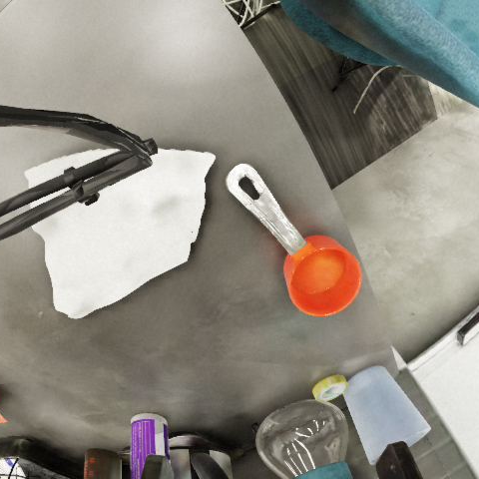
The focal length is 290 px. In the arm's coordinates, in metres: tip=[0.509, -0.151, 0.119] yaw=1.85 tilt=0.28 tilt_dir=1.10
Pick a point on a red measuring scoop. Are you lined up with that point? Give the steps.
Red measuring scoop: at (337, 273)
Going straight down, the gripper lands at: (225, 265)
Error right in the image ≈ 0.087 m
Error up in the image ≈ -0.011 m
Image right, in the arm's axes = (cos(yaw), sin(yaw)) = (cos(1.85), sin(1.85)) = (-0.276, 0.961)
Image up, in the arm's axes = (-sin(yaw), cos(yaw)) = (-0.961, -0.276)
Move = error right * image right + error up * image up = 0.087 * (-0.276, 0.961) + (-0.011) * (-0.961, -0.276) = (-0.013, 0.087) m
New position = tip + move = (0.509, -0.151) + (-0.013, 0.087) = (0.496, -0.064) m
Length of the move = sqrt((-0.013)^2 + 0.087^2) = 0.088 m
Lined up (within 0.02 m)? 0.088 >= 0.02, so no
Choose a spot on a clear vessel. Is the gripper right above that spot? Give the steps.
Clear vessel: at (294, 432)
Going straight down, the gripper lands at: (225, 265)
Error right in the image ≈ 0.066 m
Error up in the image ≈ -0.226 m
Image right, in the arm's axes = (cos(yaw), sin(yaw)) = (cos(1.85), sin(1.85)) = (-0.276, 0.961)
Image up, in the arm's axes = (-sin(yaw), cos(yaw)) = (-0.961, -0.276)
Move = error right * image right + error up * image up = 0.066 * (-0.276, 0.961) + (-0.226) * (-0.961, -0.276) = (0.199, 0.126) m
New position = tip + move = (0.509, -0.151) + (0.199, 0.126) = (0.708, -0.025) m
Length of the move = sqrt(0.199^2 + 0.126^2) = 0.236 m
Lined up (within 0.02 m)? 0.236 >= 0.02, so no
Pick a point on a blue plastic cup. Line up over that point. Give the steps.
Blue plastic cup: at (376, 406)
Going straight down, the gripper lands at: (225, 265)
Error right in the image ≈ 0.167 m
Error up in the image ≈ -0.198 m
Image right, in the arm's axes = (cos(yaw), sin(yaw)) = (cos(1.85), sin(1.85)) = (-0.276, 0.961)
Image up, in the arm's axes = (-sin(yaw), cos(yaw)) = (-0.961, -0.276)
Move = error right * image right + error up * image up = 0.167 * (-0.276, 0.961) + (-0.198) * (-0.961, -0.276) = (0.144, 0.215) m
New position = tip + move = (0.509, -0.151) + (0.144, 0.215) = (0.653, 0.064) m
Length of the move = sqrt(0.144^2 + 0.215^2) = 0.259 m
Lined up before moving (within 0.02 m)? 0.259 >= 0.02, so no
